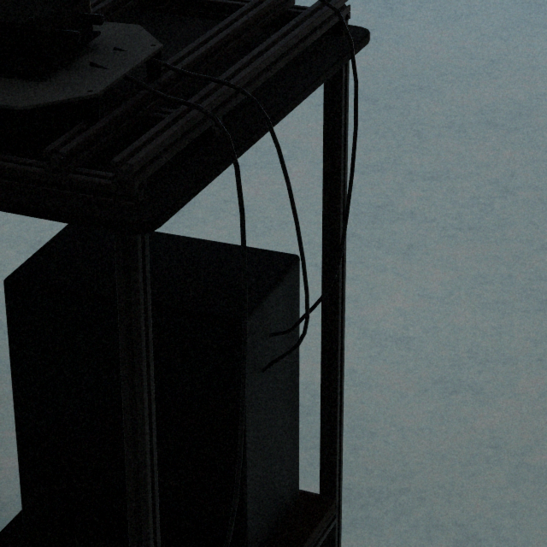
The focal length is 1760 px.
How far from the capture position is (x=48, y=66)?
1.412 metres

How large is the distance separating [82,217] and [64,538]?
0.634 metres

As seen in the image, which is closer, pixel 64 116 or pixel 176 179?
pixel 176 179

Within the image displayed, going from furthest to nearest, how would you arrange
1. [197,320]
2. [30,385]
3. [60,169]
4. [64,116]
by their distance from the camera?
[30,385] > [197,320] > [64,116] > [60,169]

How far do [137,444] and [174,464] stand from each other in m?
0.337

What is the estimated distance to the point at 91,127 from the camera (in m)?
1.385

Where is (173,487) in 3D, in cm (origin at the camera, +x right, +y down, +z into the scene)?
(-10.2, 21.8, 178.9)

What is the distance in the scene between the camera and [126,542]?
184.3 cm

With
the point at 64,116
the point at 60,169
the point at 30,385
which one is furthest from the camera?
the point at 30,385

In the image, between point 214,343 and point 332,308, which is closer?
point 214,343

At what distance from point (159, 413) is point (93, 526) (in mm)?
176

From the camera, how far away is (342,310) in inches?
72.72

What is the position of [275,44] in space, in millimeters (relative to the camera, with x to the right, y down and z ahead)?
(2, -205, 1577)

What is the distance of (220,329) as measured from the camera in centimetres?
168.4

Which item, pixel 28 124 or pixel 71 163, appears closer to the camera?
pixel 71 163

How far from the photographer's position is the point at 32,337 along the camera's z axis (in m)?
1.772

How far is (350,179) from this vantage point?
1666 millimetres

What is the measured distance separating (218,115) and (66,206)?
0.566 ft

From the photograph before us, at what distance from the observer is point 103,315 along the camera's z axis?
1728mm

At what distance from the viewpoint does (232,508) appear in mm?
1549

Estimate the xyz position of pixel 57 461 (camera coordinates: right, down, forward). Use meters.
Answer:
(-0.225, 0.196, 1.830)

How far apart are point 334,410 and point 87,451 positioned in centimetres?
27.1

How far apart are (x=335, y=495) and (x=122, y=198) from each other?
0.689 metres
